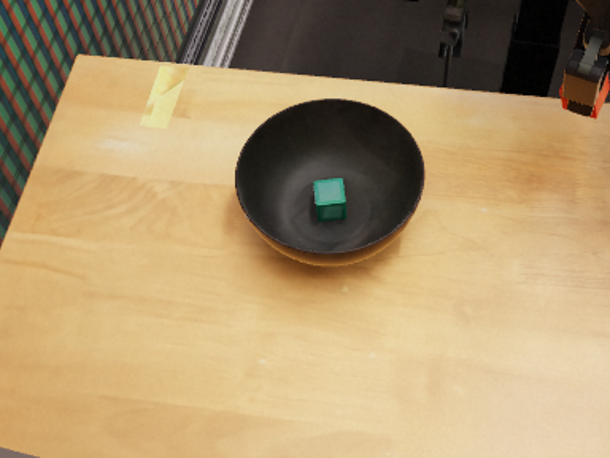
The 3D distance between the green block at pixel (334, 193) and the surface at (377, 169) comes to 2.5 inches.
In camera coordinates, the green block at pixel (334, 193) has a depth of 32.8 inches.
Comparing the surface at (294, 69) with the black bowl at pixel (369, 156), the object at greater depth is the surface at (294, 69).
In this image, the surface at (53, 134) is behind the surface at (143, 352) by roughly 5.4 inches.
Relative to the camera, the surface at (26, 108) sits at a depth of 51.7 inches.
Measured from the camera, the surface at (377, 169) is 34.3 inches away.
